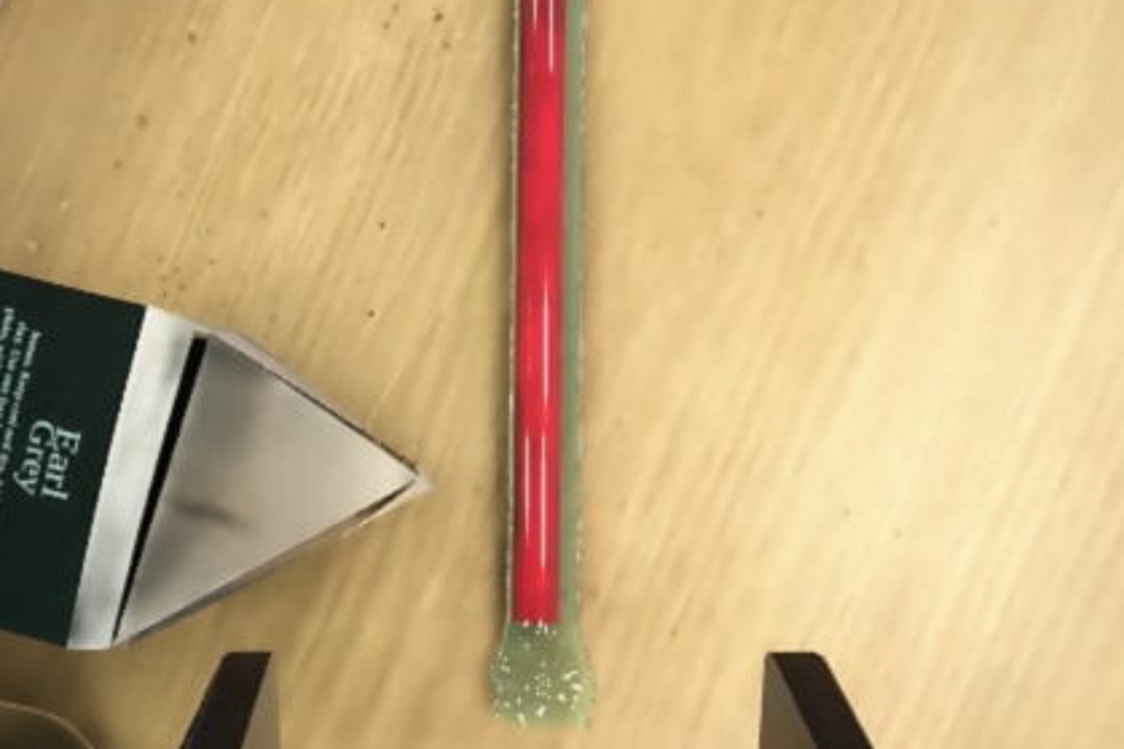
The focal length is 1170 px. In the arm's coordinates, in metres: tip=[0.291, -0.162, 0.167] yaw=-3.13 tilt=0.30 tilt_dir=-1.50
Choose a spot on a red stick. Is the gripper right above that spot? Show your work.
Red stick: pixel (543, 299)
Spot straight below the gripper: (505, 561)
Gap right in the image ≈ 0.009 m
Gap up in the image ≈ 0.065 m
Image right, in the arm's axes = (cos(yaw), sin(yaw)) = (cos(-3.13), sin(-3.13)) = (-1.000, -0.012)
Image up, in the arm's axes = (-sin(yaw), cos(yaw)) = (0.012, -1.000)
Move = gap right × image right + gap up × image up = 0.009 × (-1.000, -0.012) + 0.065 × (0.012, -1.000) = (-0.008, -0.065) m
Target = tip + move = (0.291, -0.162) + (-0.008, -0.065) = (0.283, -0.227) m
Length of the move = √((-0.008)² + (-0.065)²) = 0.065 m
Lined up (within 0.02 m)? 0.065 ≥ 0.02, so no
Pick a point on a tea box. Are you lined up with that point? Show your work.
Tea box: pixel (33, 495)
Spot straight below the gripper: (505, 561)
Gap right in the image ≈ -0.096 m
Gap up in the image ≈ 0.021 m
Image right, in the arm's axes = (cos(yaw), sin(yaw)) = (cos(-3.13), sin(-3.13)) = (-1.000, -0.012)
Image up, in the arm's axes = (-sin(yaw), cos(yaw)) = (0.012, -1.000)
Move = gap right × image right + gap up × image up = -0.096 × (-1.000, -0.012) + 0.021 × (0.012, -1.000) = (0.096, -0.020) m
Target = tip + move = (0.291, -0.162) + (0.096, -0.020) = (0.387, -0.182) m
Length of the move = √(0.096² + (-0.020)²) = 0.098 m
Lined up (within 0.02 m)? 0.098 ≥ 0.02, so no
